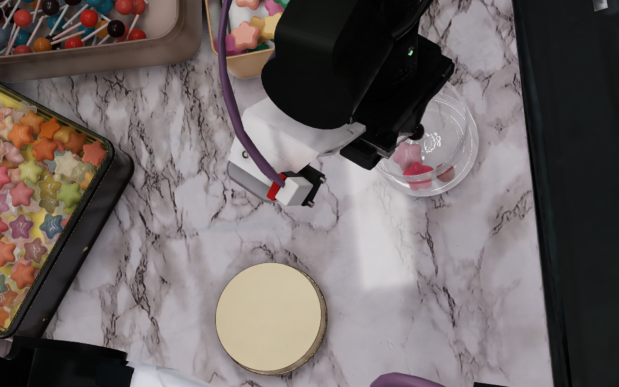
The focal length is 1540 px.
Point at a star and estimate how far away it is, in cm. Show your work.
Pixel: (26, 274)
Opposite edges: (16, 286), (30, 266)
Apparent size = √((30 − 16)² + (286 − 266)²) = 24 px
True size ≈ 1.9 cm
Distance = focal length × true size ÷ apparent size = 1540 × 1.9 ÷ 24 = 121.9 cm
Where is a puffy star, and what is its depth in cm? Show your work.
Pixel: (246, 32)
Opposite edges: (244, 20), (247, 48)
Apparent size = √((247 − 244)² + (48 − 20)²) = 28 px
True size ≈ 2.2 cm
Distance = focal length × true size ÷ apparent size = 1540 × 2.2 ÷ 28 = 121.0 cm
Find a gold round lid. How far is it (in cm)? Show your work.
Pixel: (263, 325)
Opposite edges: (231, 358), (311, 278)
Apparent size = √((311 − 231)² + (358 − 278)²) = 113 px
True size ≈ 8.4 cm
Distance = focal length × true size ÷ apparent size = 1540 × 8.4 ÷ 113 = 114.5 cm
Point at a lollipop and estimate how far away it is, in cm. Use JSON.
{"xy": [115, 26], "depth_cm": 121.4}
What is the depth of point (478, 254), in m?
1.14
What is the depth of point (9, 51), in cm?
124.3
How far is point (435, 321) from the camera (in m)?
1.13
